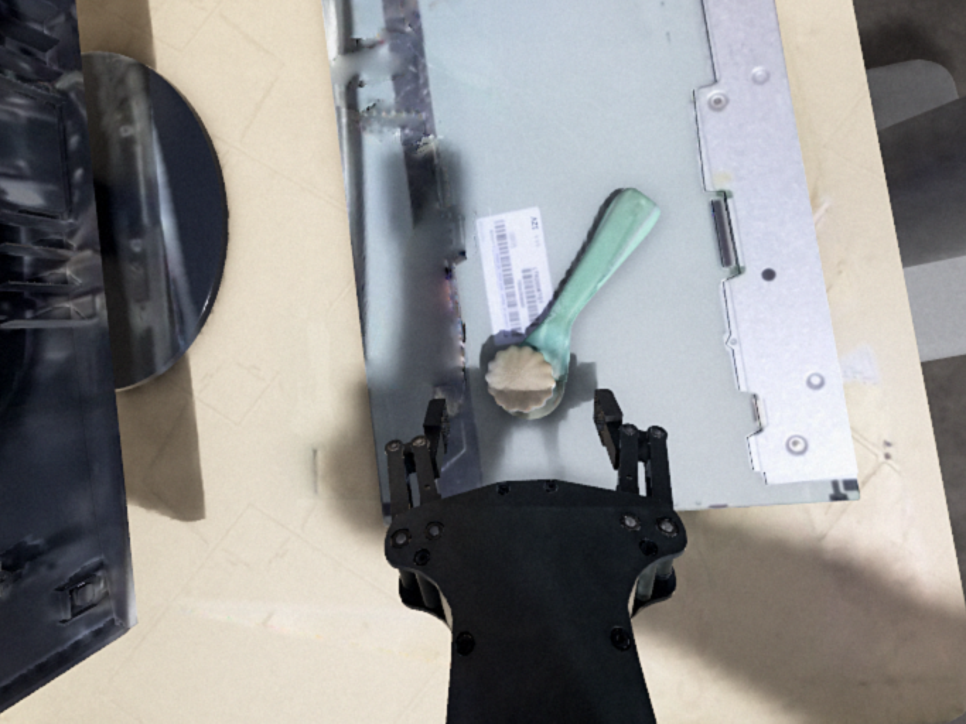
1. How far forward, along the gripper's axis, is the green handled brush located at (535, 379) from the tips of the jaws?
0.019 meters
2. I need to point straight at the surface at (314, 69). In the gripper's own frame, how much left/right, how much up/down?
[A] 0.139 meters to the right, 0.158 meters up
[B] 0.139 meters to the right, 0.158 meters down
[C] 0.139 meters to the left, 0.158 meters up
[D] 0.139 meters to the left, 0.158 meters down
[C]
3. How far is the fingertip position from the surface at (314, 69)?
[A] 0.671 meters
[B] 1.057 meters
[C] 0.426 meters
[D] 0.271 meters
[D]
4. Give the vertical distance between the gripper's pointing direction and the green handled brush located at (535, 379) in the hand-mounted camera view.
0.004 meters up
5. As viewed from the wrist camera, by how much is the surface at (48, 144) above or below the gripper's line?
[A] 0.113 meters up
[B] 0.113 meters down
[A]
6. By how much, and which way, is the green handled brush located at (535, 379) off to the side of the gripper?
0.009 meters to the right
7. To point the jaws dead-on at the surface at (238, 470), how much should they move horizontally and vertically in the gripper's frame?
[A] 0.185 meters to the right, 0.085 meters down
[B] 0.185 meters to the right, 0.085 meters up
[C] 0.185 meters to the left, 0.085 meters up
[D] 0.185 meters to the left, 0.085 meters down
[D]
